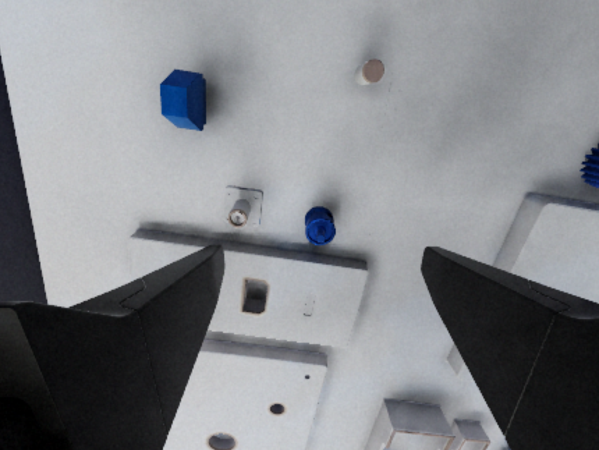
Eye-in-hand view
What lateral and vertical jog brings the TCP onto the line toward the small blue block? Left: 4.7 cm, up: 5.5 cm.
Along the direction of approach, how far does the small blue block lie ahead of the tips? 1.3 cm.
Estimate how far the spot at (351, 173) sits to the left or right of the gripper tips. Right: 1.5 cm.
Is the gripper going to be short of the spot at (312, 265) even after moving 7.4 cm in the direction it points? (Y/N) N.
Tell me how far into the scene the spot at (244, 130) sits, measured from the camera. 13.1 cm.
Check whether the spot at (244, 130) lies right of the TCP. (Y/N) N.
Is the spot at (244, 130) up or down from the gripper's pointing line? Up.
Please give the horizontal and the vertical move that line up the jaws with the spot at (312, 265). Left: 0.2 cm, down: 1.9 cm.
